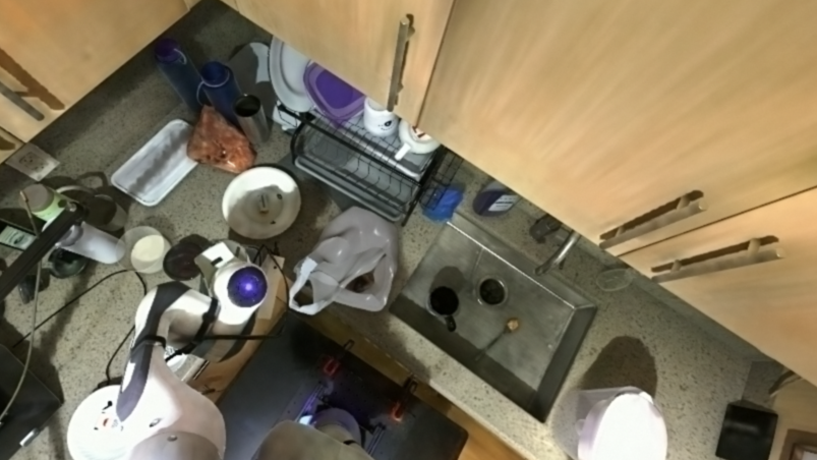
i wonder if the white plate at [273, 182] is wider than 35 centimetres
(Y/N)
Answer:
N.
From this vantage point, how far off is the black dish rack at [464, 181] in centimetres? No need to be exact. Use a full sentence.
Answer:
From the lens, the black dish rack at [464, 181] is about 130 centimetres away.
